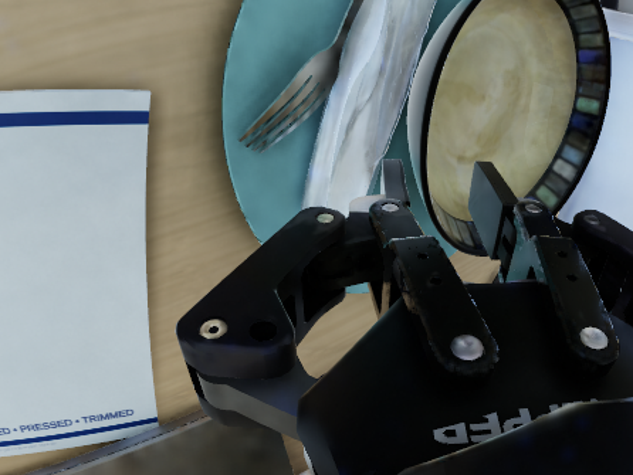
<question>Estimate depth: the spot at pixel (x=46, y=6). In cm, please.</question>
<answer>14.0 centimetres.</answer>
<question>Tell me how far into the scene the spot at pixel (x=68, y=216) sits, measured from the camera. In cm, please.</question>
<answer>18.4 centimetres.</answer>
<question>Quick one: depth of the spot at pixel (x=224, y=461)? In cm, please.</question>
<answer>31.6 centimetres.</answer>
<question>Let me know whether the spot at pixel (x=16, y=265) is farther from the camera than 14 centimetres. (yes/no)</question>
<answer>Yes.</answer>
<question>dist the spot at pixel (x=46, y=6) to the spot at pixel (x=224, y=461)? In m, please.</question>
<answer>0.332 metres.</answer>
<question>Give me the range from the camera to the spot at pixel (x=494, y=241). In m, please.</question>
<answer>0.133 metres.</answer>
